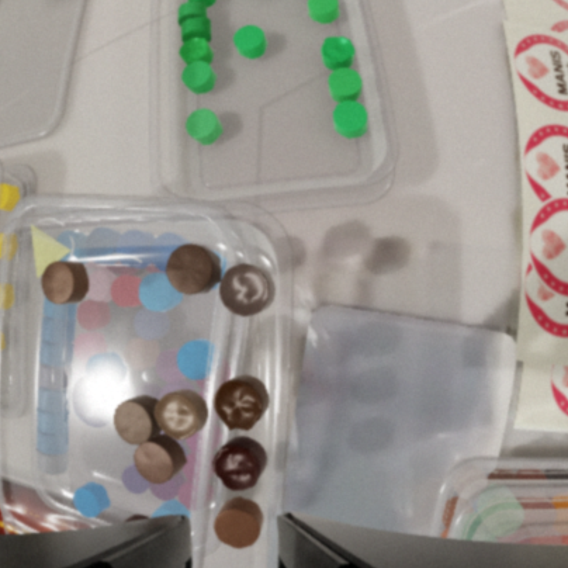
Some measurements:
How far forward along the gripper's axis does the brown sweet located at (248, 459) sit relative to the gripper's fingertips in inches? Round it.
About 2in along the axis.

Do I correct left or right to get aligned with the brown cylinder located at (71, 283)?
The answer is left.

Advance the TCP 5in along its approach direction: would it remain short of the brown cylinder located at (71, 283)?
no

